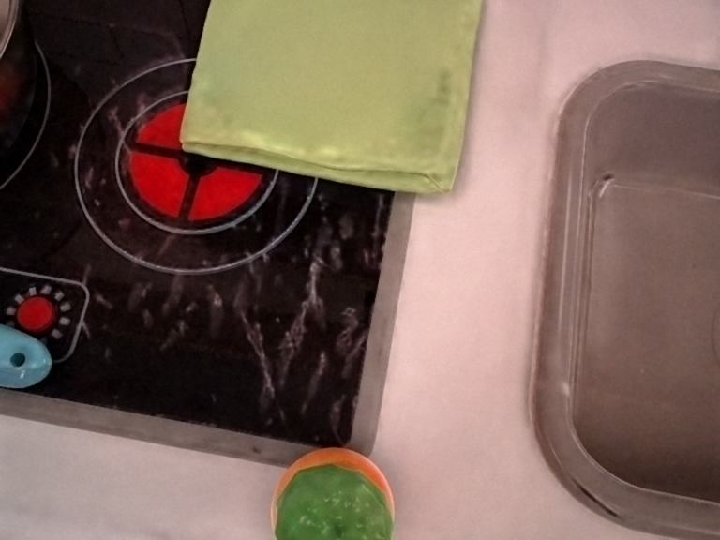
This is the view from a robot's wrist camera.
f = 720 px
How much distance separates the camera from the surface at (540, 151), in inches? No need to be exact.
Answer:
11 inches
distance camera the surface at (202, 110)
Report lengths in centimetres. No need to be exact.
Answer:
27 centimetres
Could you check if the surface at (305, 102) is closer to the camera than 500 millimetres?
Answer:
yes
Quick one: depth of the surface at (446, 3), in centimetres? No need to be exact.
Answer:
30 centimetres
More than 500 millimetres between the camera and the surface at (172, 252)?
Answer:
no
